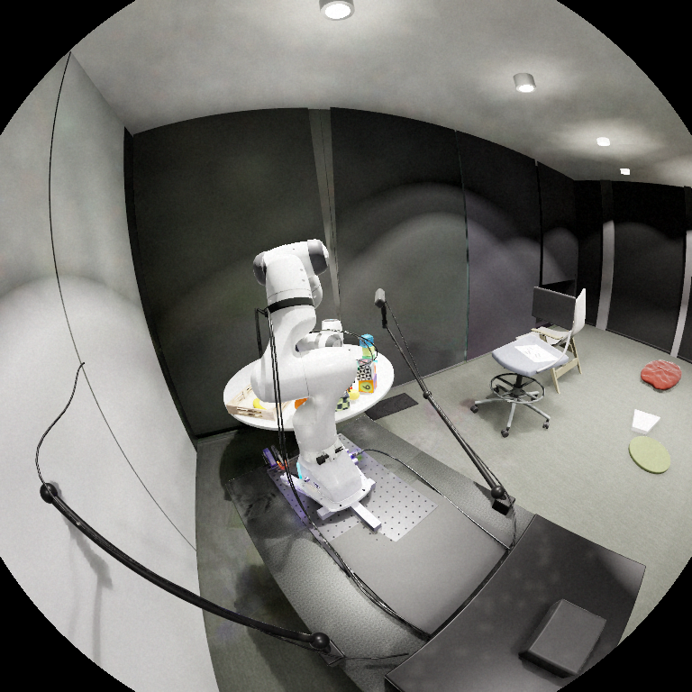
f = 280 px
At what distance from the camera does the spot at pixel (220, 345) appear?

Close to 201 cm.

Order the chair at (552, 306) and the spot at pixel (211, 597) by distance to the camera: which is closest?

The spot at pixel (211, 597) is the nearer one.

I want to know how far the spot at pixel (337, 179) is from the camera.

Its depth is about 190 cm.

